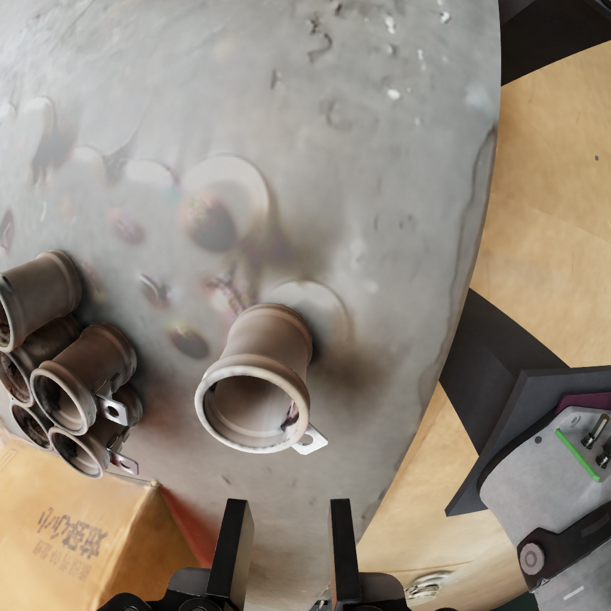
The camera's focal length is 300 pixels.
(1) How should the jaws travel relative to themselves to get to the head tube located at column 56, row 288? Give it in millimetres.
Solution: left: 181 millimeters, then up: 57 millimeters, then forward: 106 millimeters
(2) what's the in-plane offset to the surface at column 125, row 201 from the tool tip's line
Give it in millimetres.
Solution: left: 120 millimeters, then up: 113 millimeters
(3) Determine the axial distance between the fingertips and the surface at column 125, row 222. Give it in millimetres.
Solution: 130 millimeters
(4) In this image, how far are the gripper's fingertips from the surface at column 569, row 495? Give it in millimetres.
Solution: 266 millimeters
(5) What would it take, sideways and vertically, for the arm to point at the surface at column 125, row 222? Give it in millimetres.
Solution: left: 122 millimeters, then up: 98 millimeters
(6) How far forward must the end effector still travel before its fingertips draw even with the surface at column 125, row 201? Give it in millimetres.
Solution: 129 millimeters
